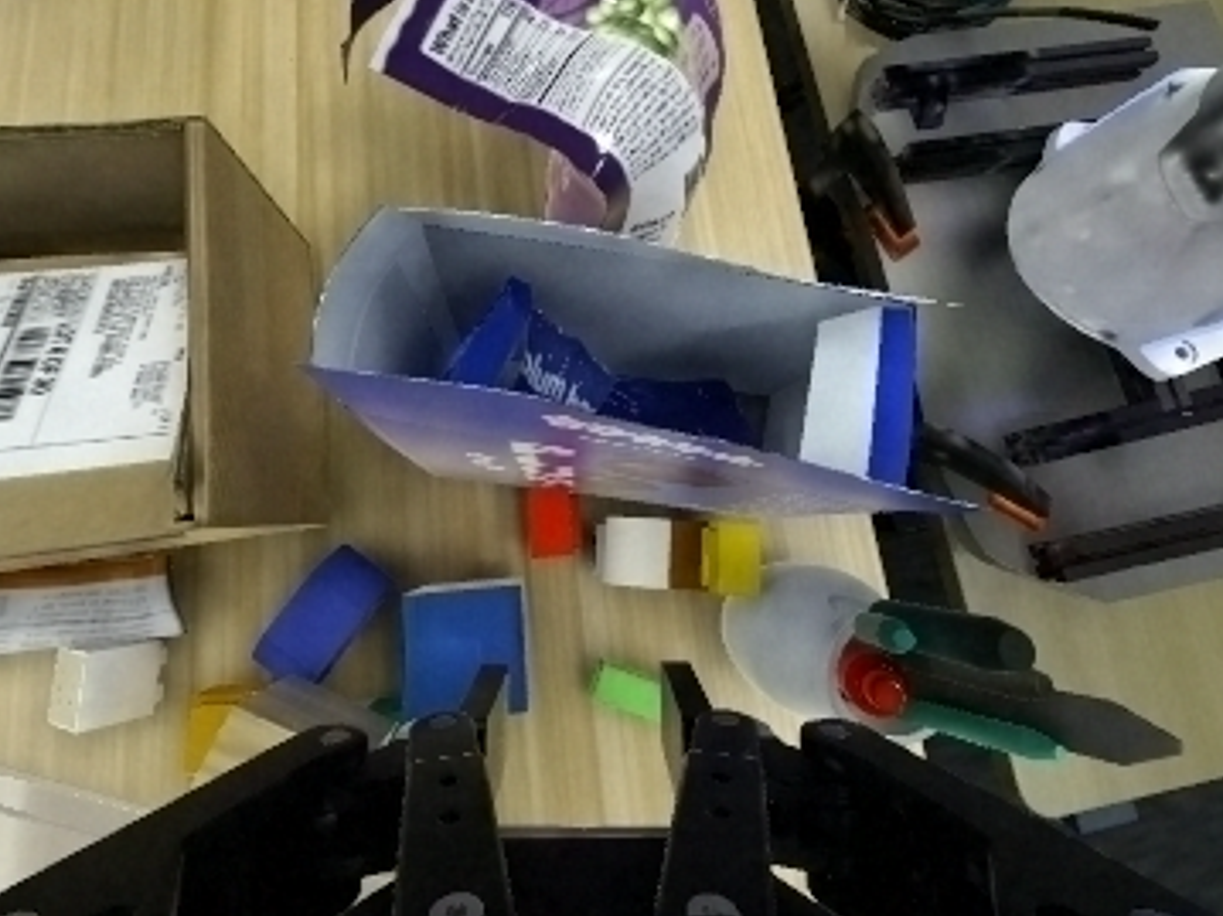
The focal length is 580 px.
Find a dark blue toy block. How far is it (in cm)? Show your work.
Position in the image: (325, 614)
Endpoints: (293, 596), (351, 640)
Size in pixels = √((351 − 293)² + (640 − 596)²) = 73 px
True size ≈ 3.3 cm
Depth = focal length × true size / size in pixels = 580 × 3.3 / 73 = 26.2 cm
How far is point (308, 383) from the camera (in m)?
0.296
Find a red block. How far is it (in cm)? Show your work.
Position in the image: (546, 509)
Endpoints: (551, 487), (557, 554)
Size in pixels = √((557 − 551)² + (554 − 487)²) = 67 px
True size ≈ 3.1 cm
Depth = focal length × true size / size in pixels = 580 × 3.1 / 67 = 26.8 cm
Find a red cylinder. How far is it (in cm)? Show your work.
Position in the image: (873, 682)
Endpoints: (838, 664), (908, 699)
Size in pixels = √((908 − 838)² + (699 − 664)²) = 78 px
True size ≈ 2.4 cm
Depth = focal length × true size / size in pixels = 580 × 2.4 / 78 = 17.8 cm
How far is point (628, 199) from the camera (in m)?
0.267
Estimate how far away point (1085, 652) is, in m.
0.383
